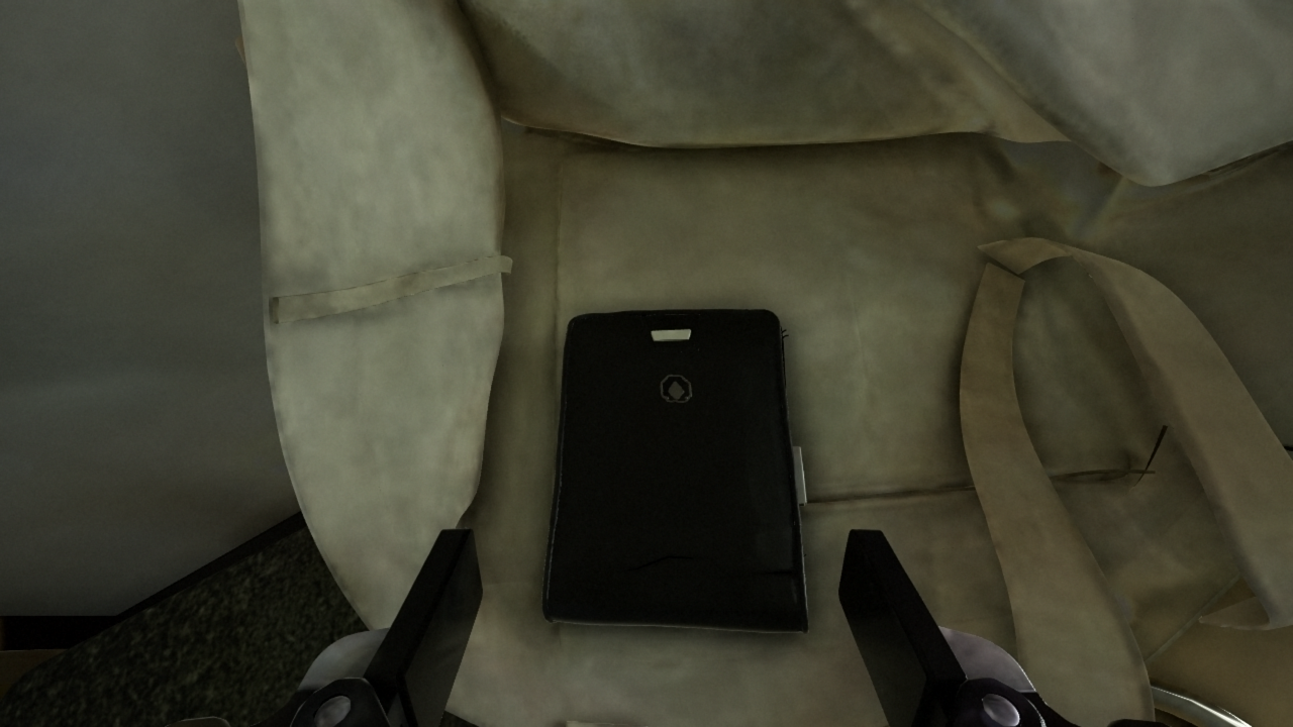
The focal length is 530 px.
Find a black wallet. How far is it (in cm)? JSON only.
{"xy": [666, 537], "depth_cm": 16.7}
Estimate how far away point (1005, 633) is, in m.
0.16
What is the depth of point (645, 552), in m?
0.17
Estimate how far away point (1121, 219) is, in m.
0.23
